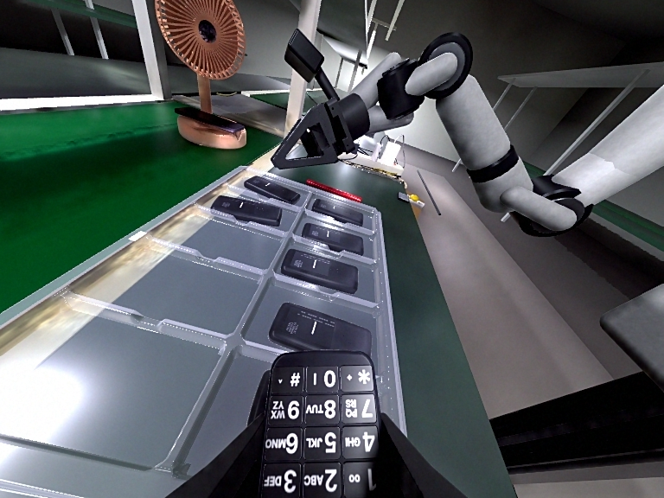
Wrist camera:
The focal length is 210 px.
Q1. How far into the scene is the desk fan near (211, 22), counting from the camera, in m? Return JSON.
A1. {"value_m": 0.446}

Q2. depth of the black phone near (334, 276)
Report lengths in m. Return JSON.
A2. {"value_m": 0.286}

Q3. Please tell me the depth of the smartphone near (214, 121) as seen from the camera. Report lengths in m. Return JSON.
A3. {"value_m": 0.521}

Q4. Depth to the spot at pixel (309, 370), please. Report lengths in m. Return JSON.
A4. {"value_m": 0.089}

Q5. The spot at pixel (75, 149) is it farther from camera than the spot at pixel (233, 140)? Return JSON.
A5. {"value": false}

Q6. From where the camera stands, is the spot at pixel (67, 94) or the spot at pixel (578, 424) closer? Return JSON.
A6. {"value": "spot at pixel (578, 424)"}

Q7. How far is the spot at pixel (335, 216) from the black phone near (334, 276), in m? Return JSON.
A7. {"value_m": 0.166}

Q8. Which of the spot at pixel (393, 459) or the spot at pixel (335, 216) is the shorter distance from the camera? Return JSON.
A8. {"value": "spot at pixel (393, 459)"}

